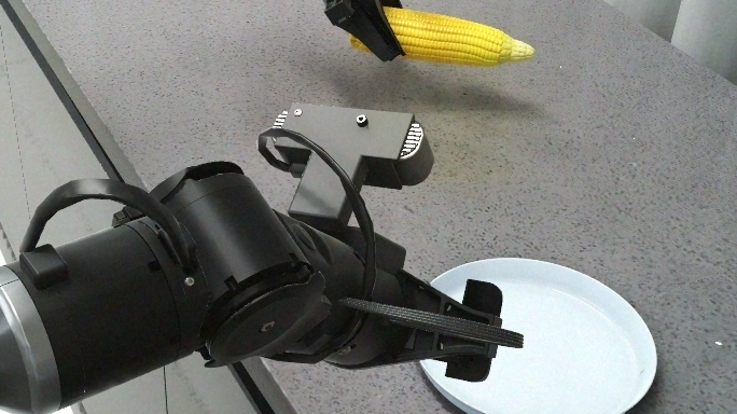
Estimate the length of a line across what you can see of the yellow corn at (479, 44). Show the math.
Actual size: about 12.7 cm
Opposite edges: (394, 32), (535, 52)
Apparent size = sqrt((535 - 394)^2 + (52 - 32)^2) = 142 px
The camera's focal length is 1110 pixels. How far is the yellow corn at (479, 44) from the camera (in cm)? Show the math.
Depth = focal length * actual size / apparent size = 1110 * 12.7 / 142 = 99.3 cm
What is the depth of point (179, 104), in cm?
105.7
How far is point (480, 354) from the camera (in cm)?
53.1
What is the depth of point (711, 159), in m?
0.975
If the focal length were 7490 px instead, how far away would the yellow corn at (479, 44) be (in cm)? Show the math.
Depth = focal length * actual size / apparent size = 7490 * 12.7 / 142 = 669.9 cm
